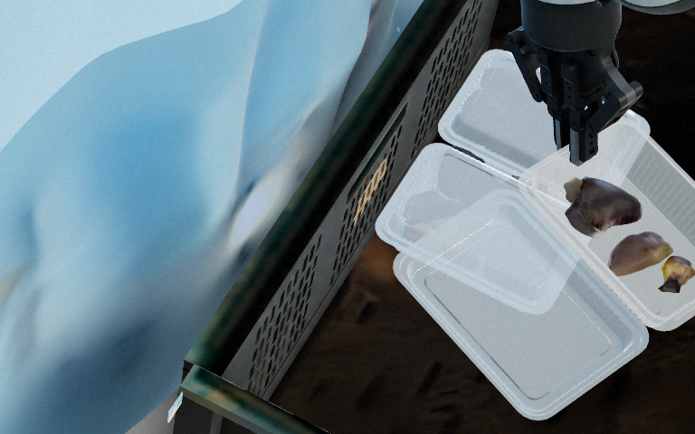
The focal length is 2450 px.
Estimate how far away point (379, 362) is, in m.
2.131
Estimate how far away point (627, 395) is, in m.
2.142
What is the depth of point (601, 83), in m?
1.861
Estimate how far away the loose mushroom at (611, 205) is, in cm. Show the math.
Physical size ~ 6.0 cm
Edge pixels: (566, 209), (641, 204)
Apparent size = sqrt((641 - 566)**2 + (209 - 204)**2) = 75 px
Distance from the camera = focal length * physical size / apparent size = 2450 * 6.0 / 75 = 196.0 cm
